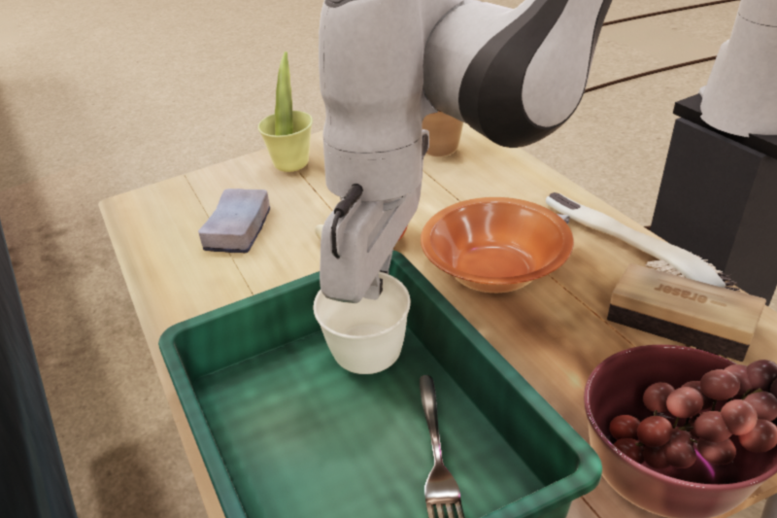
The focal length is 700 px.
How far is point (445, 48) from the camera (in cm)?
56.7
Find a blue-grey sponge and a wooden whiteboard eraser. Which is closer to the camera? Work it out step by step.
Blue-grey sponge: at (249, 216), depth: about 91.8 cm
Wooden whiteboard eraser: at (707, 312), depth: about 66.1 cm
Depths: 66.1 < 91.8
Answer: wooden whiteboard eraser
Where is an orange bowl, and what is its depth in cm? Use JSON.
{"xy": [493, 256], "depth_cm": 82.8}
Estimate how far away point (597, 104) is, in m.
2.004
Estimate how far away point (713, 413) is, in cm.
52.2
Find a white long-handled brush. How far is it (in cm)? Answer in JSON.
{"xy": [673, 265], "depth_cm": 73.6}
